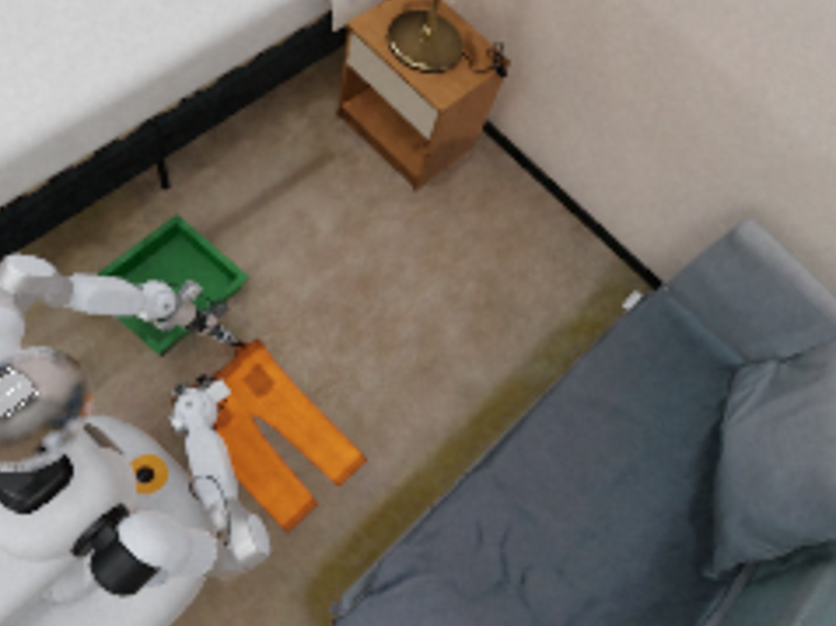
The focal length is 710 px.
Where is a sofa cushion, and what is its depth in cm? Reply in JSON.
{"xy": [771, 470], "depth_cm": 178.7}
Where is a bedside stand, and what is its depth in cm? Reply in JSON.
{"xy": [418, 103], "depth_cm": 216.8}
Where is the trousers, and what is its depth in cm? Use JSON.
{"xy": [253, 389], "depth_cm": 206.9}
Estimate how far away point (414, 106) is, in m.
2.191
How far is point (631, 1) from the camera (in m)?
1.947
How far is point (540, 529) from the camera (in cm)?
181.1
